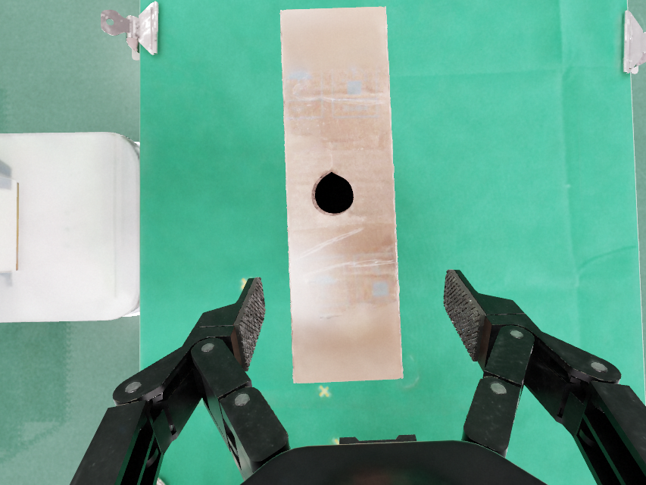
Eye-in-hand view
depth check: the brown cardboard box at (323, 181) beyond the point at (191, 350)? Write 1 for yes and 0 for no.
1
delta depth the point at (445, 45) vs the point at (480, 408)?
Roughly 32.2 cm farther from the camera.
From the camera, how far is the point at (166, 468)?
Roughly 40.3 cm.
What's the depth of the bulldog clip at (632, 33) in this frame?
The camera is 39.2 cm from the bulldog clip at (632, 33).
